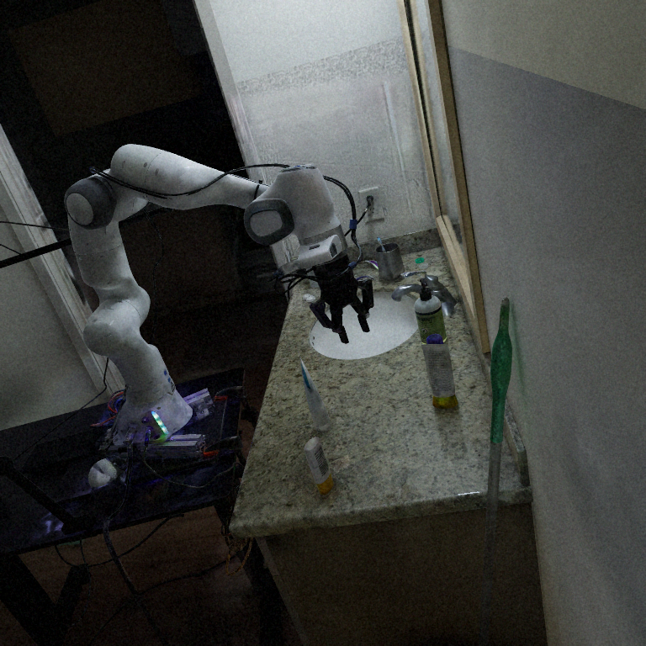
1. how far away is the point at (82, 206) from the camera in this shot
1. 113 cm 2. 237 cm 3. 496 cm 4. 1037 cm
1
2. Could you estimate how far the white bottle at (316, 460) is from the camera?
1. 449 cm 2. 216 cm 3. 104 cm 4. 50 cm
3
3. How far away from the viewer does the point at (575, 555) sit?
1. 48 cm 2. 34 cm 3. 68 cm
3
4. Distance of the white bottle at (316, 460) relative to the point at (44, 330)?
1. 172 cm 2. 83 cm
1
